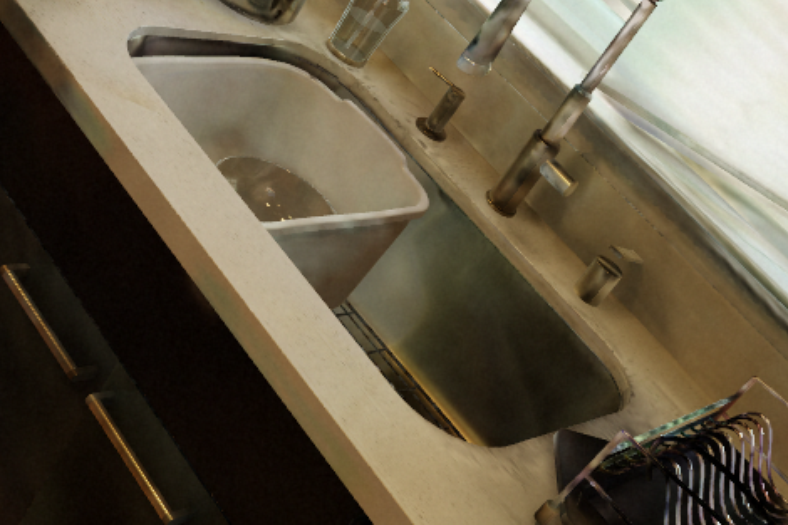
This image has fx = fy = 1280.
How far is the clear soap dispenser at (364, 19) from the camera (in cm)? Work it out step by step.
Physical size ≈ 6.8 cm
Opposite edges: (345, 8), (387, 34)
Apparent size = √((387 − 345)² + (34 − 8)²) = 49 px
Depth = focal length × physical size / apparent size = 1280 × 6.8 / 49 = 177.6 cm
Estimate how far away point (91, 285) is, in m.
1.381
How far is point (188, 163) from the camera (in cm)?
135.0
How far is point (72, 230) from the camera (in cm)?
140.0
